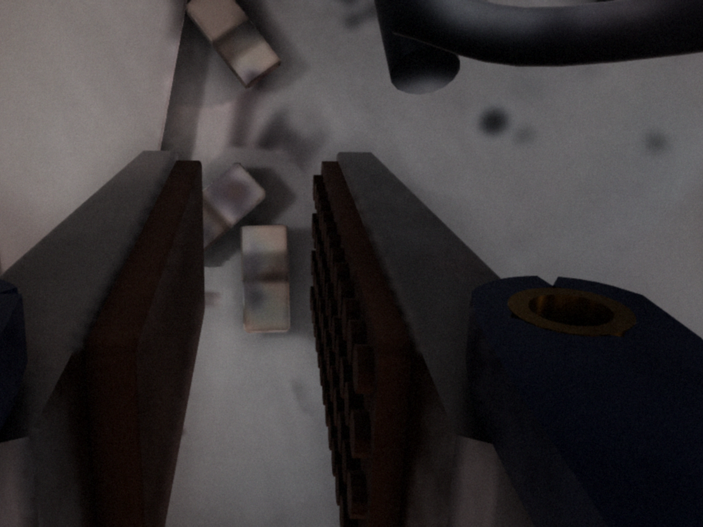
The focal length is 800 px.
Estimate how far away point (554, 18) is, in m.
0.065
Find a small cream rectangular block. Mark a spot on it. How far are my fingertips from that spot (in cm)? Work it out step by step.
Where the fingertips would meet: pixel (257, 243), depth ≈ 9.9 cm
Small cream rectangular block: pixel (262, 279), depth ≈ 11.3 cm
Ahead = object depth - fingertip depth = 11.3 - 9.9 = 1.4 cm
Right of the fingertips ≈ 0.0 cm
Down from the fingertips ≈ 0.5 cm
Distance = √(ahead² + right² + down²) = √(1.4² + 0.0² + 0.5²) = 1.5 cm
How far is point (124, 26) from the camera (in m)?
0.117
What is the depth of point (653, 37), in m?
0.062
